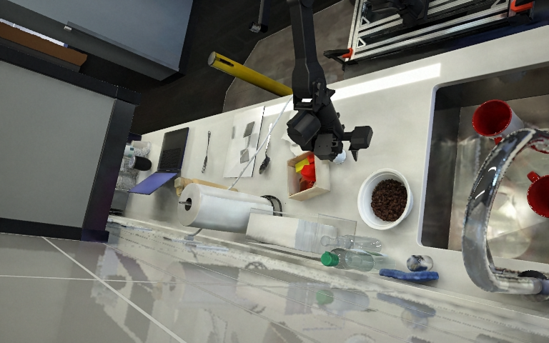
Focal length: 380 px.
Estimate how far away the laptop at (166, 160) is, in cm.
202.8
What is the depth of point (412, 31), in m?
1.108
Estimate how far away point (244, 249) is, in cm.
126.6
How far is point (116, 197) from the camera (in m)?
2.552
